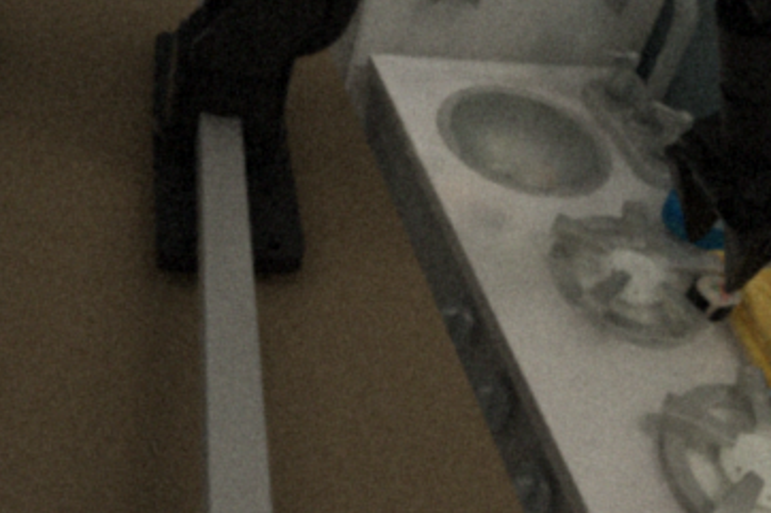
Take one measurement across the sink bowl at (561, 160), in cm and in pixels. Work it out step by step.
Actual span ≈ 15.9 cm
Edges: (436, 112), (611, 170)
Span in the image = √((611 − 436)² + (170 − 112)²) = 184 px
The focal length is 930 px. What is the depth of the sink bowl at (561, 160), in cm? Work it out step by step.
Depth = focal length × actual span ÷ span in the image = 930 × 15.9 ÷ 184 = 80.4 cm
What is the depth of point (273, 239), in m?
0.453
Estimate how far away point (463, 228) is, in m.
0.689
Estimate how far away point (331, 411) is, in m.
0.403
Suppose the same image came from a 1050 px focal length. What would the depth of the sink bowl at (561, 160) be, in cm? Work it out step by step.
Depth = focal length × actual span ÷ span in the image = 1050 × 15.9 ÷ 184 = 90.7 cm
